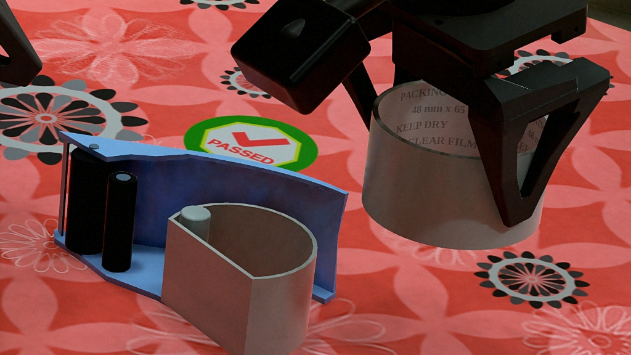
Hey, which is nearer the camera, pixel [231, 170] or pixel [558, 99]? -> pixel [558, 99]
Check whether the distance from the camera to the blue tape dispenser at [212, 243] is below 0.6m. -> no
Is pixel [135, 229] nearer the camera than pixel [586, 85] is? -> no
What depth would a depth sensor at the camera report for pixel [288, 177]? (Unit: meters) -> 1.163m
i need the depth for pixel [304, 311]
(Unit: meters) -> 1.119m
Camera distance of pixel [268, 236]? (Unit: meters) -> 1.154m
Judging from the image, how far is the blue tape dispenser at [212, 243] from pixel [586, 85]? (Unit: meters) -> 0.224m
